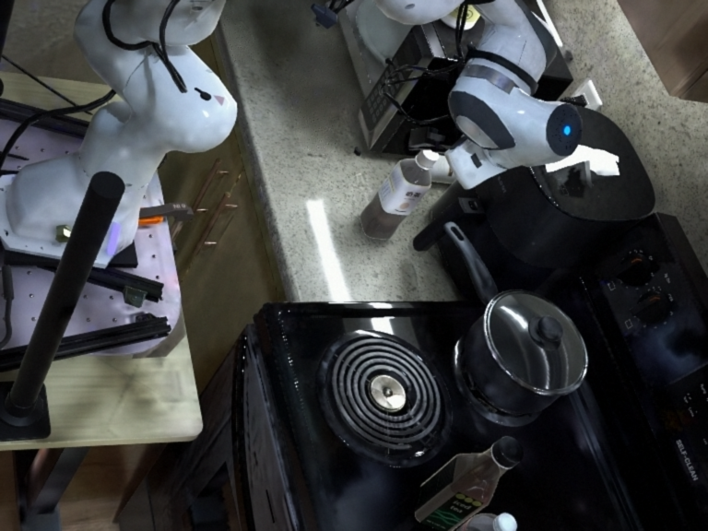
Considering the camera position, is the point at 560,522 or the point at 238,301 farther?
the point at 238,301

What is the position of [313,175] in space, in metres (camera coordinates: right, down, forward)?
(-0.074, -0.165, 1.832)

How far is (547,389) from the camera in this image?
156.1 cm

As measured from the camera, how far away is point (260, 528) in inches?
60.21

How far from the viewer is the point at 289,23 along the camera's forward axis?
6.733 feet

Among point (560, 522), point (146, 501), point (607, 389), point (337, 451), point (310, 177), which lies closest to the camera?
point (337, 451)

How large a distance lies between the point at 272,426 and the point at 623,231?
0.68 metres

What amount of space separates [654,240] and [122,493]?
1311 mm

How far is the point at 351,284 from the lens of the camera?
1721 mm

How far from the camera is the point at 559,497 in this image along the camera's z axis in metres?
1.58

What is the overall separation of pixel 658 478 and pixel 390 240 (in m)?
0.62

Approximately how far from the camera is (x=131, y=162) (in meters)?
1.39

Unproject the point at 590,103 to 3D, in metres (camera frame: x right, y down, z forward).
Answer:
(0.453, -0.310, 1.912)

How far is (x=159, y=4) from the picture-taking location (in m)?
1.16

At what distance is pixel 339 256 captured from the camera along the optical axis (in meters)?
1.75

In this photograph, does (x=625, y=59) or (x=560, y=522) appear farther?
(x=625, y=59)

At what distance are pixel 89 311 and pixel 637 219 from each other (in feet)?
2.96
